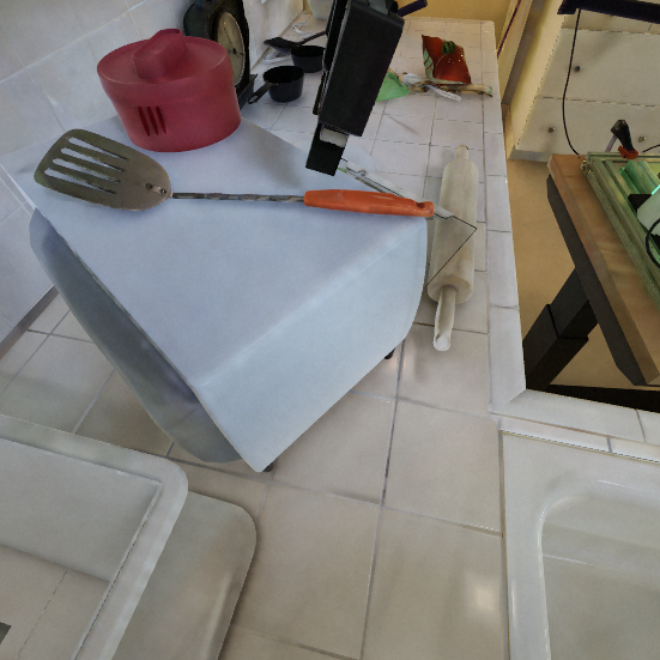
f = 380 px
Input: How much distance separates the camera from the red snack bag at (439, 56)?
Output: approximately 841 mm
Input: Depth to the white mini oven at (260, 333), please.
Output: approximately 237 mm
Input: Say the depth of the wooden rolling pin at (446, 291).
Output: approximately 466 mm
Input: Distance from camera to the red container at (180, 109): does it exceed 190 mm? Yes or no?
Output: yes
